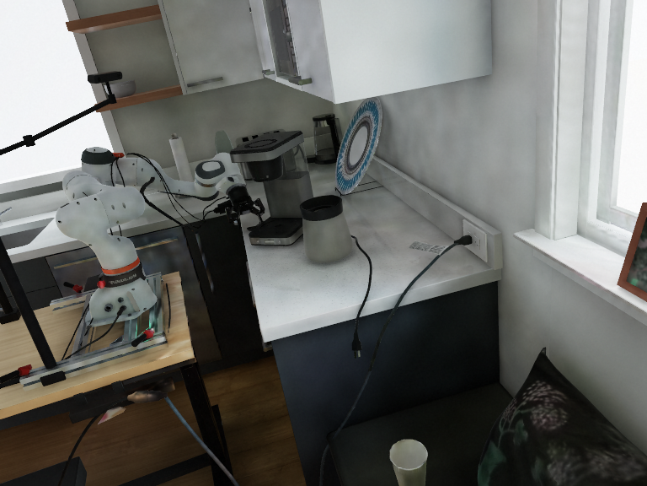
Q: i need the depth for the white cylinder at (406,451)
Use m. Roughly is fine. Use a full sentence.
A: The white cylinder at (406,451) has a depth from the camera of 1.2 m.
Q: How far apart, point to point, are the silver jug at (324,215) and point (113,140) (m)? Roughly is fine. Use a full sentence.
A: Measured in 3D, the distance from the silver jug at (324,215) to point (113,140) is 1.7 m.
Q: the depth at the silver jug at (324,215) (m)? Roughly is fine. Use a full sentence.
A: The silver jug at (324,215) lies at roughly 1.4 m from the camera.
